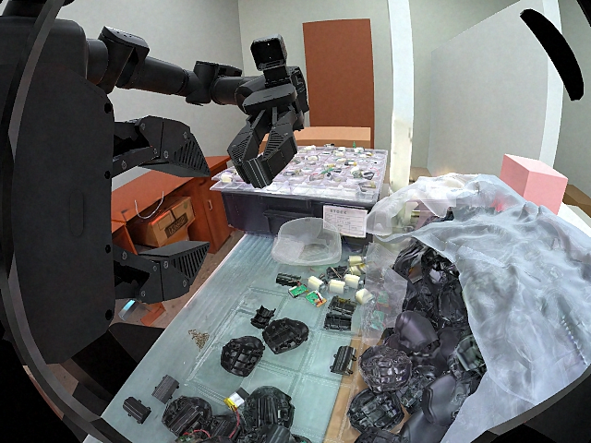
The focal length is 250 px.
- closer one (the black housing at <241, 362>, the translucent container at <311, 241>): black housing
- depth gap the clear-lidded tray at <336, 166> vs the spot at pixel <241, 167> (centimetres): 31.2
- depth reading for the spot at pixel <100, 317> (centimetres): 6.0
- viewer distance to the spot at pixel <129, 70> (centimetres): 39.3
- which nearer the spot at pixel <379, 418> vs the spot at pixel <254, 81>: spot at pixel <379, 418>
